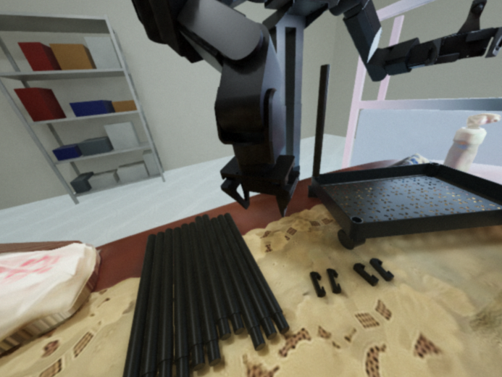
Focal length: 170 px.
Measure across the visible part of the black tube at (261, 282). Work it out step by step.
Real size ≈ 23.7 cm
Opposite edges: (229, 213), (285, 332)
Apparent size = sqrt((285 - 229)^2 + (332 - 213)^2) = 132 px
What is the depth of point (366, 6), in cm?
64.0
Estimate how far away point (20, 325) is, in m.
0.221
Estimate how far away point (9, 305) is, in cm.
22.1
